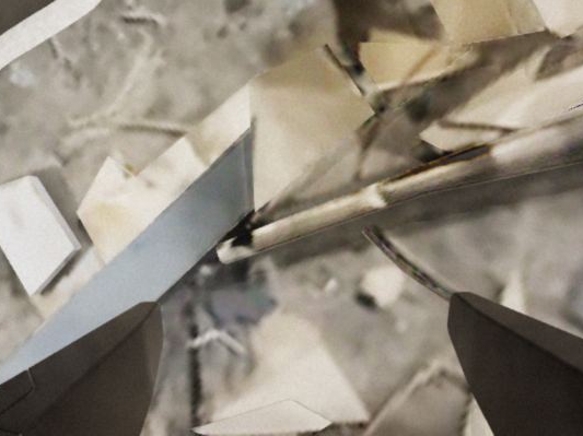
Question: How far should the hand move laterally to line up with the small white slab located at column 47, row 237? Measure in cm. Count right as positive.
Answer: -8.8

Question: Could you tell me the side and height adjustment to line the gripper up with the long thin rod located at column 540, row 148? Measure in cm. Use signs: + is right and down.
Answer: 7.9, -3.0

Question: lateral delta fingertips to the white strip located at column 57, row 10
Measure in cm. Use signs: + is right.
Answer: -8.7

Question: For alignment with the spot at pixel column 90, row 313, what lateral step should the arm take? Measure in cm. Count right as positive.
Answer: -7.3

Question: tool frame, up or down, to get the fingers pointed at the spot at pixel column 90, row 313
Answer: down

